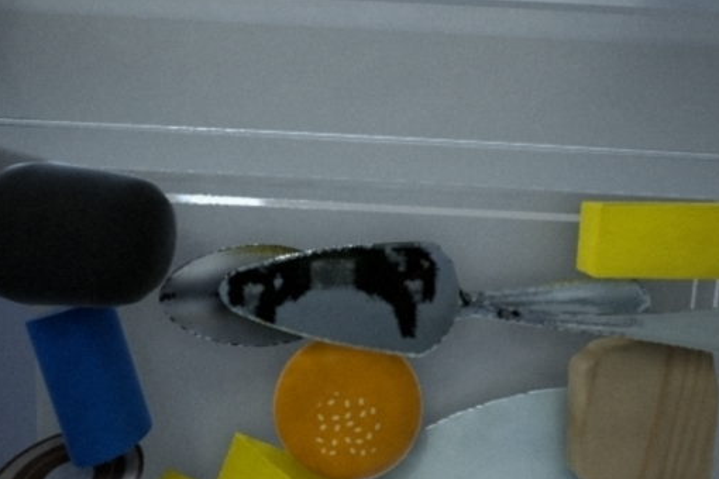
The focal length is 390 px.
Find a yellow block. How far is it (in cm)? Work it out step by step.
Pixel: (663, 240)
Edges: (666, 278), (667, 203)
Apparent size = sqrt((667 - 666)^2 + (278 - 203)^2) = 75 px
True size: about 2.9 cm
Depth = focal length * true size / apparent size = 390 * 2.9 / 75 = 15.1 cm
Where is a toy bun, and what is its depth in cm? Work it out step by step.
Pixel: (379, 406)
Edges: (273, 400), (419, 428)
Apparent size = sqrt((419 - 273)^2 + (428 - 400)^2) = 149 px
True size: about 6.0 cm
Depth = focal length * true size / apparent size = 390 * 6.0 / 149 = 15.7 cm
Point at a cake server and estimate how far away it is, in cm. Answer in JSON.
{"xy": [343, 293], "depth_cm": 14.9}
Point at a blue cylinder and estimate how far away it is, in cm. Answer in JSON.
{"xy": [90, 382], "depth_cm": 14.1}
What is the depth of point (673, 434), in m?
0.159
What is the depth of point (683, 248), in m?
0.148
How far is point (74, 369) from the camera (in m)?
0.139
